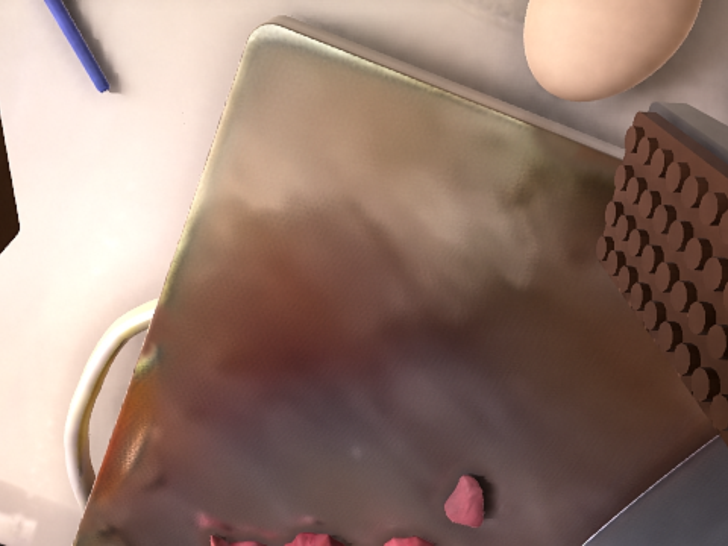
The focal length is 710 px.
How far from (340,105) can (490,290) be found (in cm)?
8.1

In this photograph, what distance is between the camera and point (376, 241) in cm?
24.0

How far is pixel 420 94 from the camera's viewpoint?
0.724ft

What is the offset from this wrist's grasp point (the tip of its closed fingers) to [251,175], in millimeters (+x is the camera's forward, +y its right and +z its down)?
(131, -30, -13)

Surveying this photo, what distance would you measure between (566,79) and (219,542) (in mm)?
219

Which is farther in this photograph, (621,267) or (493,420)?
(493,420)

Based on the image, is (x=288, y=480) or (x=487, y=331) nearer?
(x=487, y=331)

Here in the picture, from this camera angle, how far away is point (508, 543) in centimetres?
29.2

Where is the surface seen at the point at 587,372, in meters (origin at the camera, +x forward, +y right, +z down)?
(0.260, 0.080, 0.036)

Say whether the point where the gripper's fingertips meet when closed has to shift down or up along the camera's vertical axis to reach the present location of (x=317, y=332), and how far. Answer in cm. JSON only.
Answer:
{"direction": "down", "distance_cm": 4.0}

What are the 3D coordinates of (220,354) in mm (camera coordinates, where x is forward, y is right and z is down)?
(257, -52, 29)

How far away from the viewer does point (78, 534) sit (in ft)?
0.955

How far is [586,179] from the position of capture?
0.232m

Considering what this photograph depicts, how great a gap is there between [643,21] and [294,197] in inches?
4.58

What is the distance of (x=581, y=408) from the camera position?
0.266 m

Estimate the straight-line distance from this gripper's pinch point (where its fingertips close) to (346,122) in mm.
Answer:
128

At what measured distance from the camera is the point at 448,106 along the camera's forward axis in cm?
22.2

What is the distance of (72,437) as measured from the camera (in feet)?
0.931

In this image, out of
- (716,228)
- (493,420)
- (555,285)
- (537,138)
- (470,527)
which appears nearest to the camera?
(716,228)

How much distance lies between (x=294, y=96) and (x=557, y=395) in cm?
14.2

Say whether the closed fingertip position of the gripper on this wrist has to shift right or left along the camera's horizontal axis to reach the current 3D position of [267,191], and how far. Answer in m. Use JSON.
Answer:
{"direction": "left", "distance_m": 0.025}

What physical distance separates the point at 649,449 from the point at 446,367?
8.5cm

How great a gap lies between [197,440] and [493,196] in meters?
0.144

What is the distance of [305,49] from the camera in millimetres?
215

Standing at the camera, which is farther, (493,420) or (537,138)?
(493,420)

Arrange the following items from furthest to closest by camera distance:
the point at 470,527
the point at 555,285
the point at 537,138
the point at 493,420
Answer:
the point at 470,527 > the point at 493,420 > the point at 555,285 > the point at 537,138

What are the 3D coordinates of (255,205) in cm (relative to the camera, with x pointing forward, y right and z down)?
(23.5, -3.6, -2.2)
